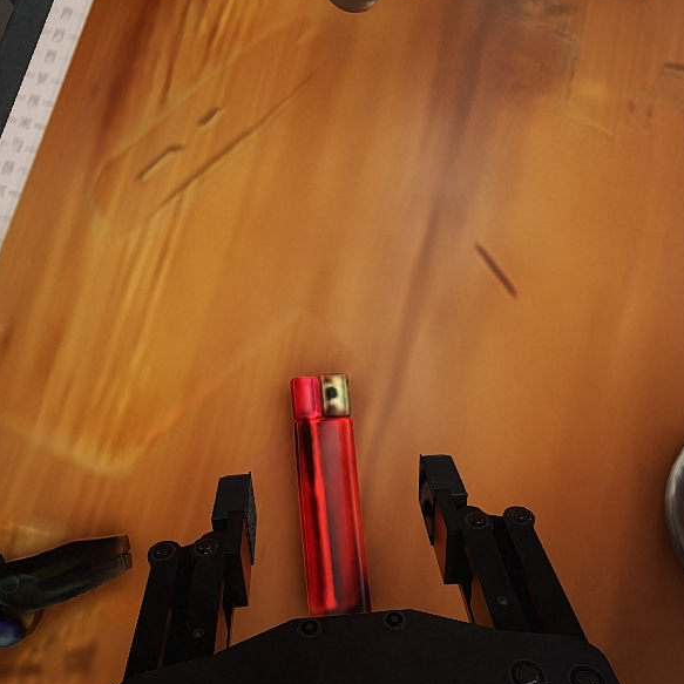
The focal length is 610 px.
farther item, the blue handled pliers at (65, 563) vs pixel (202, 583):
The blue handled pliers at (65, 563)
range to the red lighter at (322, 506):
207 millimeters
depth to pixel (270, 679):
110 millimeters
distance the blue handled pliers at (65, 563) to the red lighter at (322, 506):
87 millimeters
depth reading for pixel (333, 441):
211 millimeters
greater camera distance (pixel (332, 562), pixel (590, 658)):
Pixel (332, 562)
